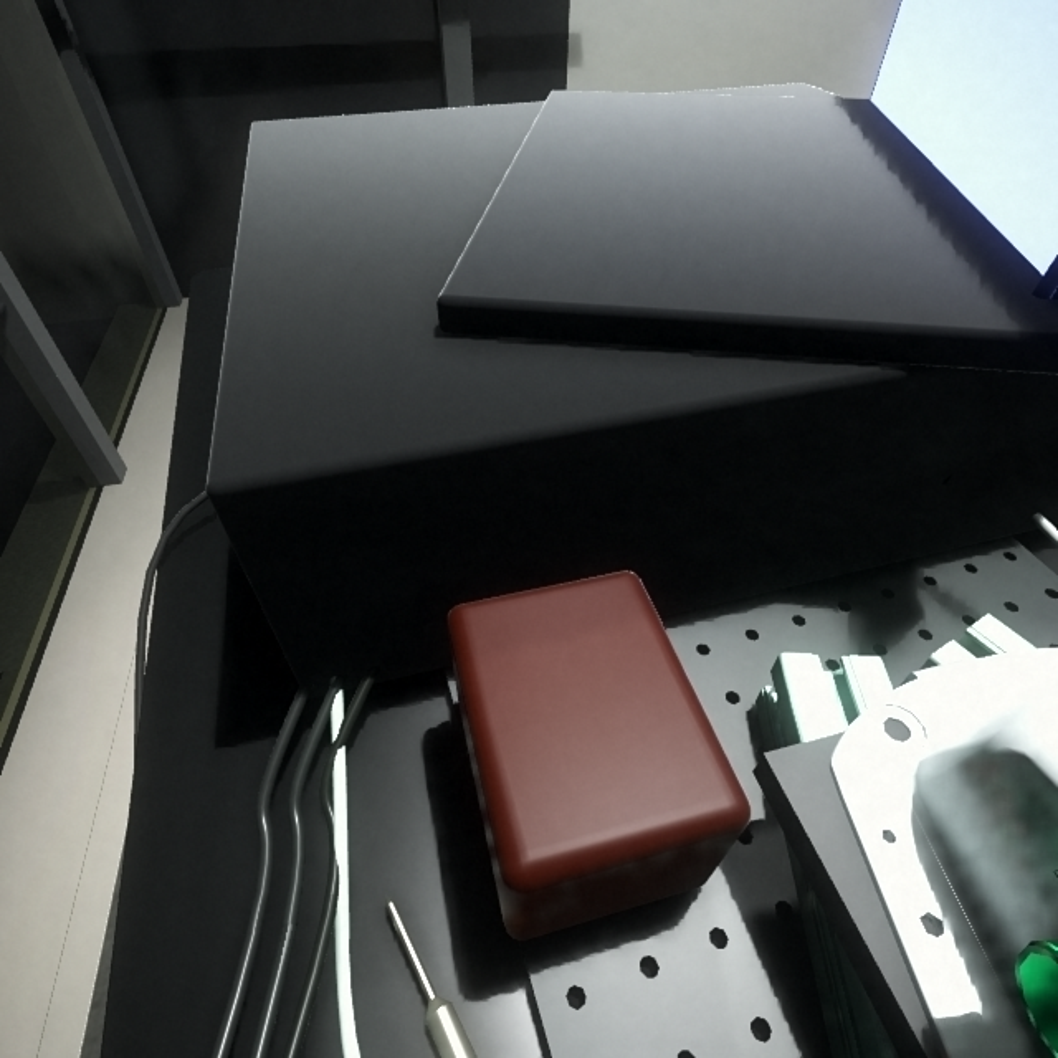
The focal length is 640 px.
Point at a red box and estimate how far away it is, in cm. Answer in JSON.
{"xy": [549, 756], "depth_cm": 18.7}
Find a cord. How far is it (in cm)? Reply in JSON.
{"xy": [331, 903], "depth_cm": 22.4}
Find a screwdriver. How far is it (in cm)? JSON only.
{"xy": [438, 1010], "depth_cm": 20.0}
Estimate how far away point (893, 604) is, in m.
0.31
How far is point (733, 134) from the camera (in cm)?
39.7
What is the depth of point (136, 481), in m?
1.52
